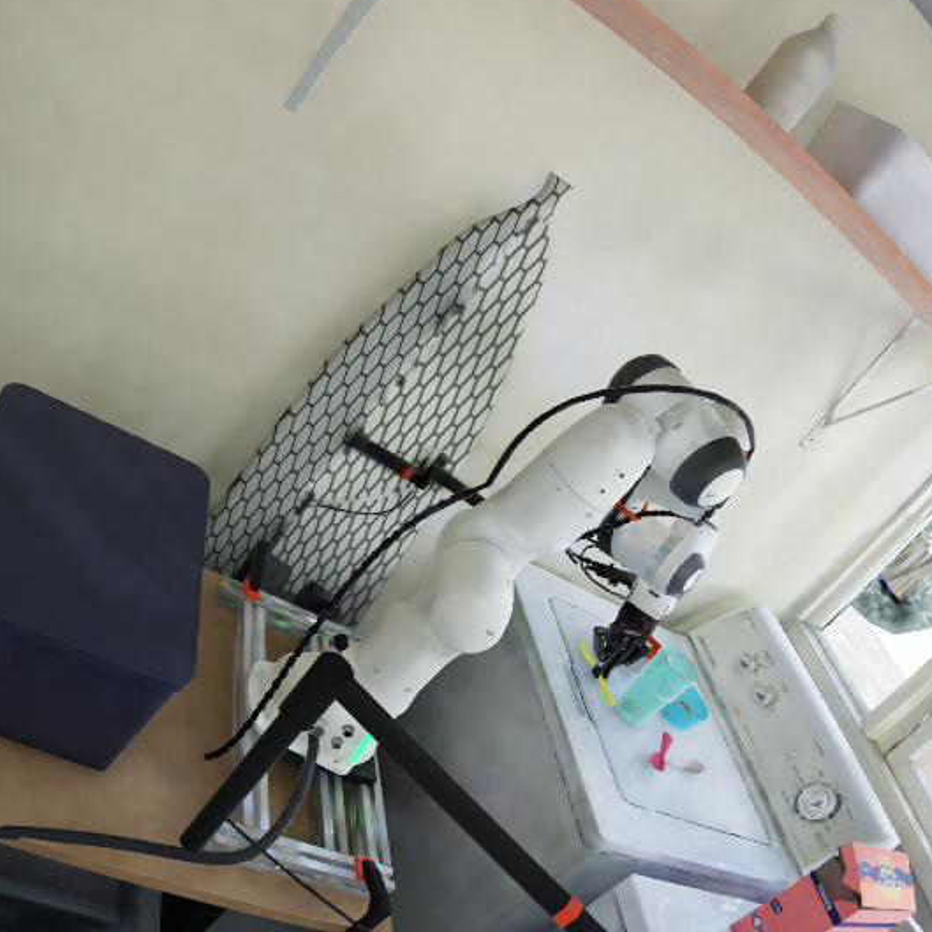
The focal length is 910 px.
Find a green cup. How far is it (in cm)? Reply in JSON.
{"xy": [666, 682], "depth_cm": 153.2}
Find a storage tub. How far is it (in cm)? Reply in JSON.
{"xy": [55, 628], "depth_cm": 90.8}
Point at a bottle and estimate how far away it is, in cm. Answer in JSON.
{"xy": [798, 76], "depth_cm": 113.2}
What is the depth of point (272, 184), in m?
1.320
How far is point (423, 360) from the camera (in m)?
1.504
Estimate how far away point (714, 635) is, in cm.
201.2
